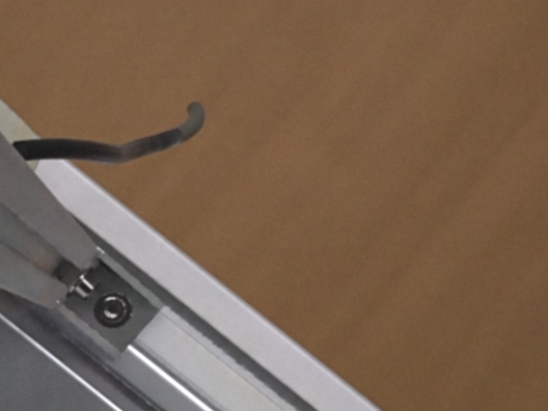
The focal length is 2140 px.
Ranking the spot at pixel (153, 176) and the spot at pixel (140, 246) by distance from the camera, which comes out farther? Out of the spot at pixel (153, 176) and the spot at pixel (140, 246), the one further from the camera is the spot at pixel (153, 176).
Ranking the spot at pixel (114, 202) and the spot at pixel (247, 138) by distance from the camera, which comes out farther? Out of the spot at pixel (114, 202) and the spot at pixel (247, 138), the one further from the camera is the spot at pixel (247, 138).
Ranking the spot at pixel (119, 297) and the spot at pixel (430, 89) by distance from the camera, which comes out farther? Out of the spot at pixel (119, 297) and the spot at pixel (430, 89), the one further from the camera is the spot at pixel (430, 89).
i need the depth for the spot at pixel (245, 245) From the lens, the spot at pixel (245, 245) is about 1.60 m away.
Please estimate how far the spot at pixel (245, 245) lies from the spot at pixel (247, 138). From the spot at pixel (245, 245) to the spot at pixel (247, 138) it is 0.08 m.
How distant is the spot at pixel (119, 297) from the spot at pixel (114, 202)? The straight-line distance between the spot at pixel (114, 202) and the spot at pixel (119, 297) is 0.04 m.
